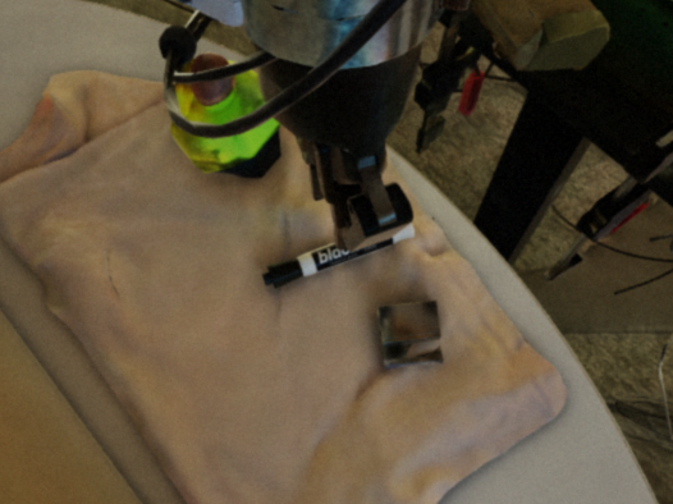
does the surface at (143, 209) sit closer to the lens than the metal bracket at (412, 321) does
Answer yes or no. no
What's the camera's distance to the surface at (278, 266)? Maybe 16.6 inches.
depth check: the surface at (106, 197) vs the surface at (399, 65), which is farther The surface at (106, 197) is further.
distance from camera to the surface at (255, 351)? It's about 16.2 inches away.
